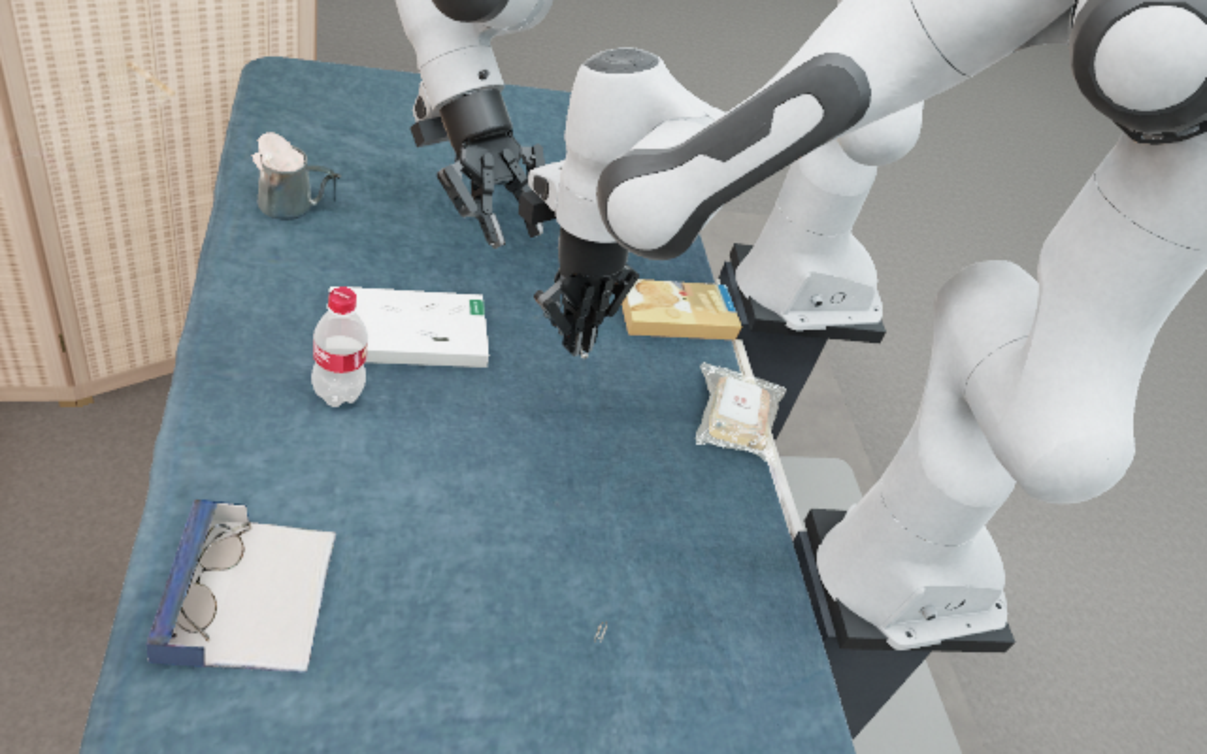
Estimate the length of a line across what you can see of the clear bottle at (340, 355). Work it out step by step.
Actual size ≈ 5.7 cm
Endpoints: (313, 354), (365, 357)
Apparent size = √((365 − 313)² + (357 − 354)²) = 52 px
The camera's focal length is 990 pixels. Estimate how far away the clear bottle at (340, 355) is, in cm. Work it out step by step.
Distance = focal length × actual size ÷ apparent size = 990 × 5.7 ÷ 52 = 108.5 cm
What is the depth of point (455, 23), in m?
1.111
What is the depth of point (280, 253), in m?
1.322
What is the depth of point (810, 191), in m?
1.310
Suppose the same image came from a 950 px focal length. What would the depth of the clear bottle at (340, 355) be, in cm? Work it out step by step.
Distance = focal length × actual size ÷ apparent size = 950 × 5.7 ÷ 52 = 104.1 cm
